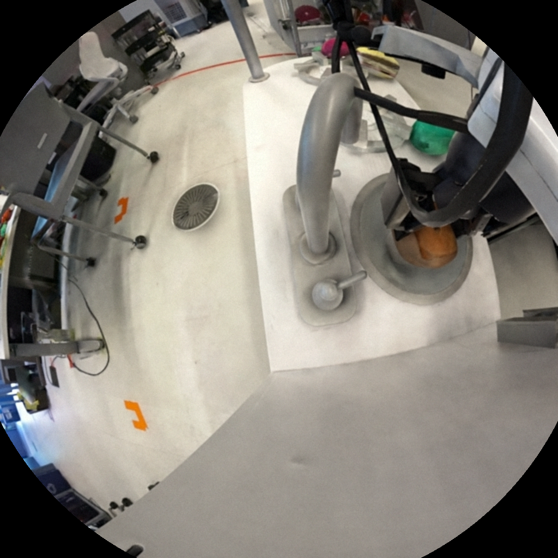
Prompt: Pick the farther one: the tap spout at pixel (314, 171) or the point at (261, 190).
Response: The point at (261, 190).

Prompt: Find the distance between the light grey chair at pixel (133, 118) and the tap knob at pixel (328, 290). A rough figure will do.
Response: 73 inches.

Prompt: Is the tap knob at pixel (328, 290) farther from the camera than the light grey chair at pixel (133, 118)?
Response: Nope.

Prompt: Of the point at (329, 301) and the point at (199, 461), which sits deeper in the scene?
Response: The point at (329, 301).

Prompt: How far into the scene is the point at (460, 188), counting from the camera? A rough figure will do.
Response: 4 inches.

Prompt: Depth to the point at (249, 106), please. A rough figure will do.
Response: 11 inches.

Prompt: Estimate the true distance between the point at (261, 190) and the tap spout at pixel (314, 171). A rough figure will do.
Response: 7 inches.

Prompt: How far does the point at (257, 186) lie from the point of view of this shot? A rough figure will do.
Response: 10 inches.

